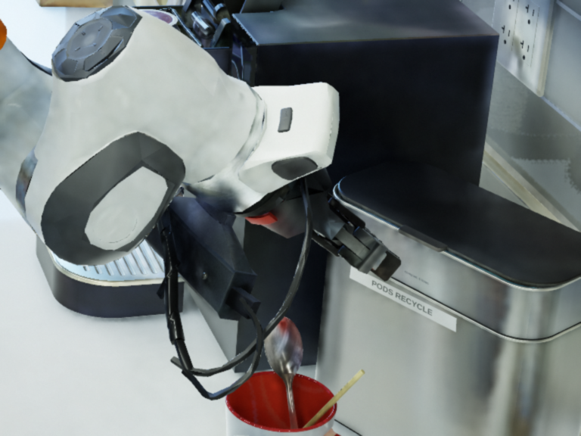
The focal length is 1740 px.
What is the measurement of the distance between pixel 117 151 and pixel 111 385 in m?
0.454

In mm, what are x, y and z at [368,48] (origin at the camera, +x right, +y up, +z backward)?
(68, 149, -1524)

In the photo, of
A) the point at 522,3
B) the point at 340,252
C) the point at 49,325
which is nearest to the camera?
the point at 340,252

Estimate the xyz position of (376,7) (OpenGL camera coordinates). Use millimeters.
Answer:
(79, 193, -1599)

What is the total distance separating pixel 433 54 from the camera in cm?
154.8

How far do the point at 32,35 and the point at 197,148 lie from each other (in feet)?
4.010

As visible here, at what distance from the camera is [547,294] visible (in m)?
1.376

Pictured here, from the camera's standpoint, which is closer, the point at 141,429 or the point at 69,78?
the point at 69,78

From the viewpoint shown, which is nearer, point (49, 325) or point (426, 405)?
point (426, 405)

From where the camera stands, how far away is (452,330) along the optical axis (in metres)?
1.434

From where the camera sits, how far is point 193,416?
5.122 feet

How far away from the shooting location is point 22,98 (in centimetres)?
127.2

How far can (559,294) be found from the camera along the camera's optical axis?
4.537ft

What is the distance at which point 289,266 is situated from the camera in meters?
1.599

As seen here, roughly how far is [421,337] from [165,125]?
0.364 metres

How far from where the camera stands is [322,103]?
1250 mm

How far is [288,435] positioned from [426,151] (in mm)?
358
